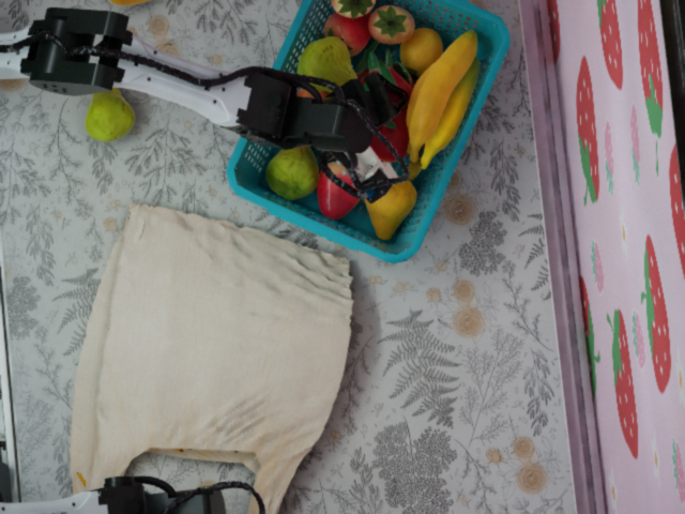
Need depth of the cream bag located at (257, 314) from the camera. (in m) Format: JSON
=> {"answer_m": 3.51}
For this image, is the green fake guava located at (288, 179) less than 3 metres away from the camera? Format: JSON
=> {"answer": false}
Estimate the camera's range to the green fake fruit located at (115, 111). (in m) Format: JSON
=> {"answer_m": 3.54}
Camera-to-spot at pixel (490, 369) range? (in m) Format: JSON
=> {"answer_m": 3.55}
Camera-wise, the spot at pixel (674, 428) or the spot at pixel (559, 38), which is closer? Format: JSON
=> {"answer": "spot at pixel (674, 428)"}
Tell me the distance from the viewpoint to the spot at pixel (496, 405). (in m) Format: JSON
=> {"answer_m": 3.54}
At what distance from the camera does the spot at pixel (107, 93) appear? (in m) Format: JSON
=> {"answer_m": 3.56}
